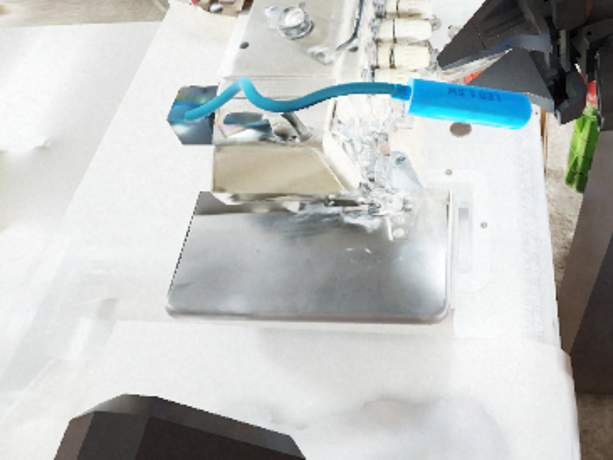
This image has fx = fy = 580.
Question: Looking at this photo, is the blue machine lamp seen at (497,115) or the overlock sewing machine seen at (316,173) farther from where the picture was taken?
Answer: overlock sewing machine

Question: How much distance separates the camera from the surface at (128,425)? Answer in m.
Answer: 0.141

Question: Give me the range from the camera to the surface at (301,76). Answer in m.
Answer: 0.403

Question: Distance from the blue machine lamp seen at (497,115) to the overlock sewing machine seen at (316,173)? Answer in m.
Answer: 0.128

Question: What's the distance between the surface at (304,262) and the surface at (351,267)? Answer in m.
Answer: 0.037

Question: Report the depth value at the surface at (415,308). Answer in m.
Answer: 0.407

Question: Give me the range from the camera to the surface at (351,267). Answer in m.
Answer: 0.435

Question: Depth of the surface at (304,262) from the viewer? Answer in m.
Answer: 0.447

